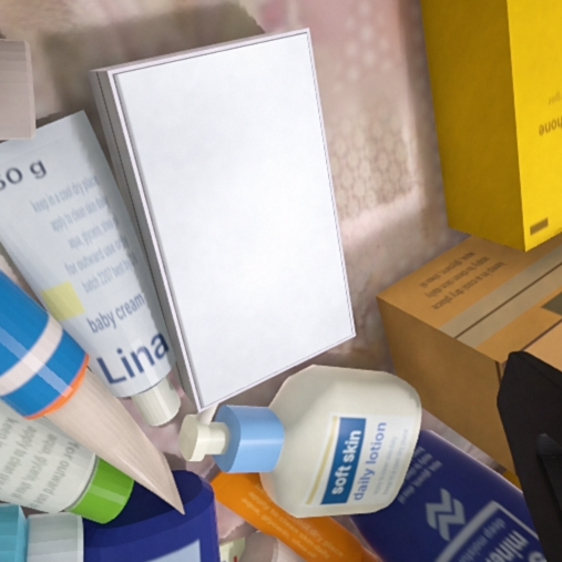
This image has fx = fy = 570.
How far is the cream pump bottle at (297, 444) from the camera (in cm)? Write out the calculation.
Physical span ≈ 7.8 cm
Opposite edges: (291, 514), (305, 368)
Span in pixels = √((305 − 291)² + (514 − 368)²) = 147 px
Depth = focal length × physical span / span in pixels = 570 × 7.8 / 147 = 30.2 cm
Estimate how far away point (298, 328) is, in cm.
28.3
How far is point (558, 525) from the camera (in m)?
0.092
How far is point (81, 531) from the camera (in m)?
0.258
